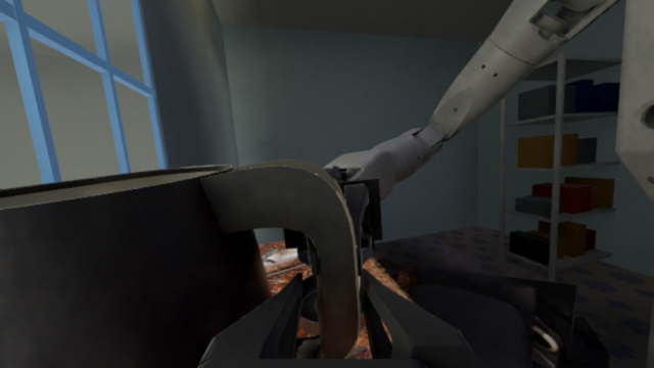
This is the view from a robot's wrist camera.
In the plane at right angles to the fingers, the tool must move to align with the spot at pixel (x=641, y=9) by 11.8in to the right and 8.3in up.
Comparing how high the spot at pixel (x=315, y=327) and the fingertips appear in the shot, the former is lower.
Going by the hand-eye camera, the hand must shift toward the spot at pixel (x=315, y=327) down.
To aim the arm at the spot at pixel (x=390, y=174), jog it 4.8in to the right and 0.6in up.
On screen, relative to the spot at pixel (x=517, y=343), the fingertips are higher.
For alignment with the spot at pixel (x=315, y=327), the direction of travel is left.
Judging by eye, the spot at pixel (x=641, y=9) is 7.8in from the camera.
